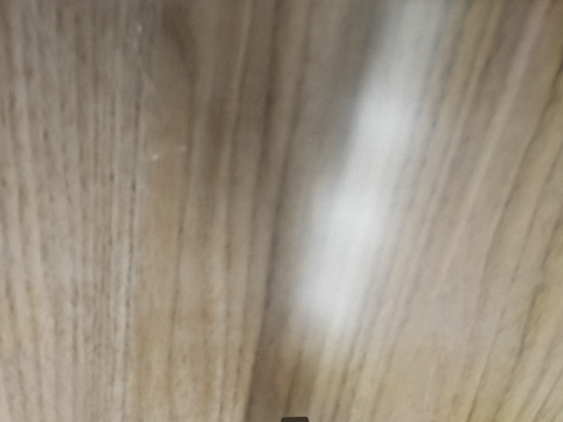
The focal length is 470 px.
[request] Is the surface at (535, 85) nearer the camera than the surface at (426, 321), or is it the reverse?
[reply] The surface at (535, 85).
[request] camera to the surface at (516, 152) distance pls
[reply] Approx. 12.8 centimeters.
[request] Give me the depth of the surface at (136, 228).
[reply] Approx. 14.2 centimeters.
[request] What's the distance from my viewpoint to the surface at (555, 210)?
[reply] Approx. 13.5 centimeters.
